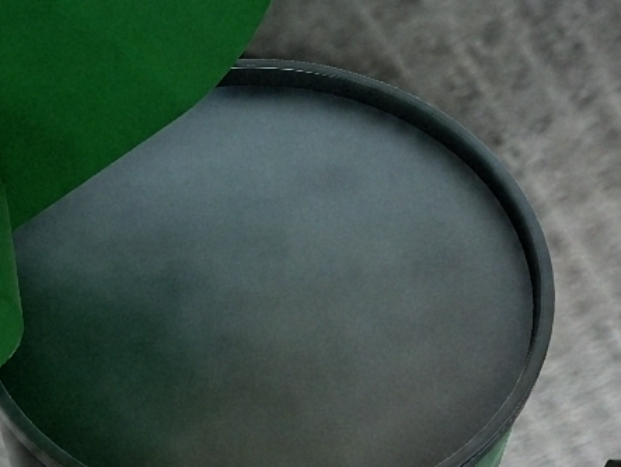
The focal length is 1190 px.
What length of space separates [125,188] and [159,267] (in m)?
0.013

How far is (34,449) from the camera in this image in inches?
4.68

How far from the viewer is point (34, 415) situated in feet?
0.407

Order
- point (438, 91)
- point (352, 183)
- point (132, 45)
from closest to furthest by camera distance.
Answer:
1. point (132, 45)
2. point (352, 183)
3. point (438, 91)

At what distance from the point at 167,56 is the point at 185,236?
4.2 cm

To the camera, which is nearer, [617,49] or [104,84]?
[104,84]

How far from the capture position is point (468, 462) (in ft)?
0.395

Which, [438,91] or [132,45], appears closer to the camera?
[132,45]

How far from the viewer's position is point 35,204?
0.111 meters

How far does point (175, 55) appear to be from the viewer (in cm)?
10.3

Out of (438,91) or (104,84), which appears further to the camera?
(438,91)

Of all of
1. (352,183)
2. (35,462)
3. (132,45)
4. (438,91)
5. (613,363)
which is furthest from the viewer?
(613,363)

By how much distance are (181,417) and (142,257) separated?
22 mm

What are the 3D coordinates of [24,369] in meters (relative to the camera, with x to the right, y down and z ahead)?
(-0.031, 0.015, 0.128)

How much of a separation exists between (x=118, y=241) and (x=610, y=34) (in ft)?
0.259

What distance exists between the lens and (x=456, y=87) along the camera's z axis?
0.567 feet

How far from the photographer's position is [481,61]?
17.0cm

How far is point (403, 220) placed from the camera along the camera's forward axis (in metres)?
0.144

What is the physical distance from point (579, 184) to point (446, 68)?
0.041 meters

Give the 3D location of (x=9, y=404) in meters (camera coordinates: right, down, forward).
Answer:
(-0.031, 0.018, 0.121)

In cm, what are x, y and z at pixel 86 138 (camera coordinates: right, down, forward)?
(-2.0, -0.9, 10.6)

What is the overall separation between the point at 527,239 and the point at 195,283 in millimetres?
39

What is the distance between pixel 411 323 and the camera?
13.5 centimetres
